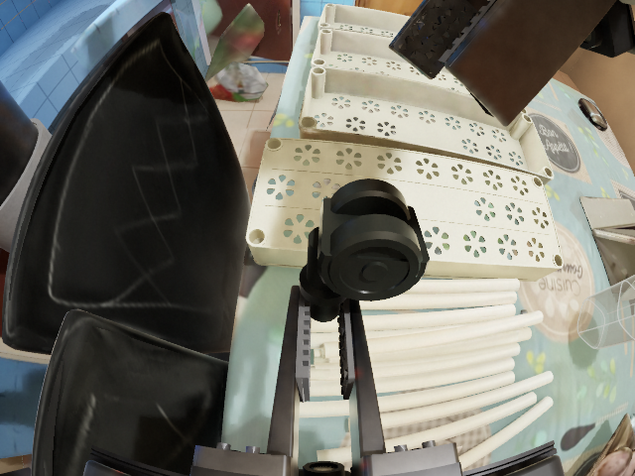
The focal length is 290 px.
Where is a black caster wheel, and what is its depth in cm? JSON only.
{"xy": [341, 260], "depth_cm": 7.7}
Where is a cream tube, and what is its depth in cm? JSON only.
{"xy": [490, 380], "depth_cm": 24.2}
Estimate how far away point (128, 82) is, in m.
0.245
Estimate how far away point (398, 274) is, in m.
0.081
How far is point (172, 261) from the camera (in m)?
0.322
